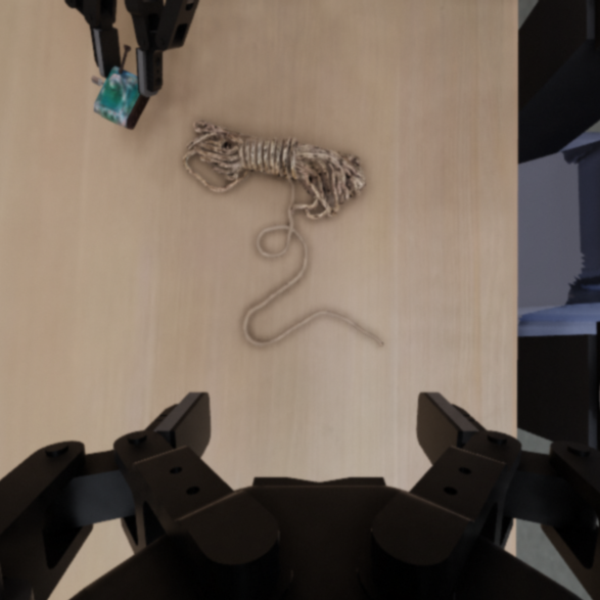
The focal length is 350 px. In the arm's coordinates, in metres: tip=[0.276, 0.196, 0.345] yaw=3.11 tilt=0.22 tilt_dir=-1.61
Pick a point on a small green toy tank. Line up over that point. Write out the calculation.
Small green toy tank: pixel (117, 107)
Spot straight below the gripper: (308, 367)
Error right in the image ≈ -0.177 m
Error up in the image ≈ 0.243 m
Image right, in the arm's axes = (cos(yaw), sin(yaw)) = (cos(3.11), sin(3.11)) = (-1.000, 0.032)
Image up, in the arm's axes = (-sin(yaw), cos(yaw)) = (-0.032, -1.000)
Move = error right · image right + error up · image up = -0.177 · (-1.000, 0.032) + 0.243 · (-0.032, -1.000) = (0.169, -0.249) m
Target = tip + move = (0.276, 0.196) + (0.169, -0.249) = (0.445, -0.053) m
Distance to move = √(0.169² + (-0.249)²) = 0.301 m
Lined up already (within 0.02 m)? 0.301 ≥ 0.02, so no
